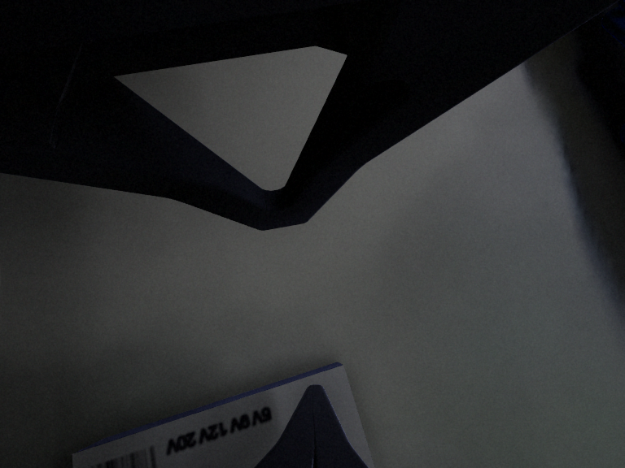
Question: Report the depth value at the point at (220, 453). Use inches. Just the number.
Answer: 4.5

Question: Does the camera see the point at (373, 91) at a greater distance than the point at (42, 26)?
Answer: Yes

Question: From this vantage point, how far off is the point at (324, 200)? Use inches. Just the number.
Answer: 2.9

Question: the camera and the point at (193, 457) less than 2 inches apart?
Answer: No

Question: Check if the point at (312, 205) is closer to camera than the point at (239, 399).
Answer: Yes

